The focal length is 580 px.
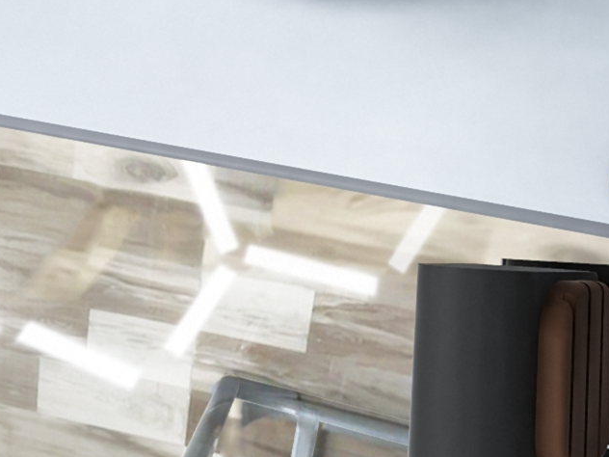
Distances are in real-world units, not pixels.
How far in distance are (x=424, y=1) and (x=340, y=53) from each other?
0.085ft

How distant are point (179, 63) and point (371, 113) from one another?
5.6 cm

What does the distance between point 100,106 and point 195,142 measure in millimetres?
30

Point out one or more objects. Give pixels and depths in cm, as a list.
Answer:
- chair [225, 394]: 84.6 cm

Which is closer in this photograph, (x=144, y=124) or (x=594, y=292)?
(x=594, y=292)

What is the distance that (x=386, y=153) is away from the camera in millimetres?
159

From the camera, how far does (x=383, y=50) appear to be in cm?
15.3

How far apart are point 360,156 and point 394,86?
0.84 inches

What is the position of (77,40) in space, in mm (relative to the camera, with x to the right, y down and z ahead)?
(-65, -54, 175)

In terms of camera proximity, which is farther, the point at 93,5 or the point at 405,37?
the point at 93,5

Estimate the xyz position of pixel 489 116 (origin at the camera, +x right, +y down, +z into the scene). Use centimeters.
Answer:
(4.9, -3.0, 15.0)

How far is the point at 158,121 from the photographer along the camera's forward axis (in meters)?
0.174

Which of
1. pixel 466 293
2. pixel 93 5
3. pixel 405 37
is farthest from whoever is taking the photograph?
pixel 93 5

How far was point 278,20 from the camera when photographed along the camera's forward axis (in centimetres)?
15.9

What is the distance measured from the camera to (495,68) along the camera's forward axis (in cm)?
14.7

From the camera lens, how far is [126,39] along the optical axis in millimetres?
171

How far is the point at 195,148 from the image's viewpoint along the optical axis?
174 millimetres

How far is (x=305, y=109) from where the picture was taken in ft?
0.532
